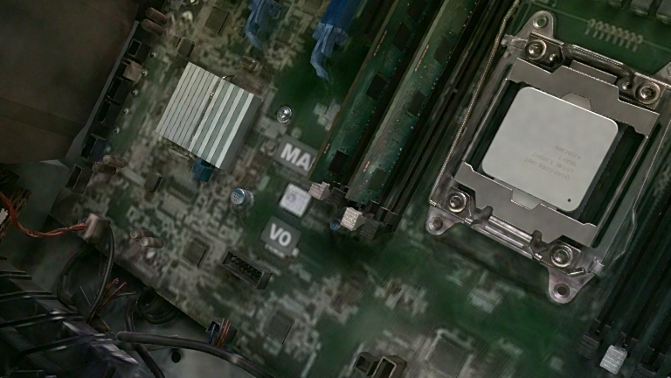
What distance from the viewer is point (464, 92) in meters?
0.310

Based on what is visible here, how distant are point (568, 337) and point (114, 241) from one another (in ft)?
0.751

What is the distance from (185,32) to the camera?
0.381 meters

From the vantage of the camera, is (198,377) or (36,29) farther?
(198,377)

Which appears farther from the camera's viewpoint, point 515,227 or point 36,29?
point 36,29

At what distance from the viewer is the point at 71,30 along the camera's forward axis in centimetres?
33.8

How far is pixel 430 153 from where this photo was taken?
12.20 inches

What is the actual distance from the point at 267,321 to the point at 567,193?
0.475 ft

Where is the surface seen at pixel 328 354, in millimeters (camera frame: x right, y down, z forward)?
(-3, 73, 321)

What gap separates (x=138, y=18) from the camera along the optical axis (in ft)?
1.254

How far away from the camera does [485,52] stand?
0.309 metres

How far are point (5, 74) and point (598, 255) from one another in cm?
26.0

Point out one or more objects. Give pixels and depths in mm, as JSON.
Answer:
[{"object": "silver cpu", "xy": [561, 155], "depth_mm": 284}, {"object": "green ram stick", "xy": [439, 34], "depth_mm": 294}]

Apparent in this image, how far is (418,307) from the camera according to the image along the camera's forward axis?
1.007ft

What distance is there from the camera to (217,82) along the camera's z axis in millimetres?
358

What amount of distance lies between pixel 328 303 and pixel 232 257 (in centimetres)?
5.4

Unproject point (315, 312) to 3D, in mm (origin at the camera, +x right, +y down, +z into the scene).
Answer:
(-9, 55, 326)

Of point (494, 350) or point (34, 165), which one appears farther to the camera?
point (34, 165)
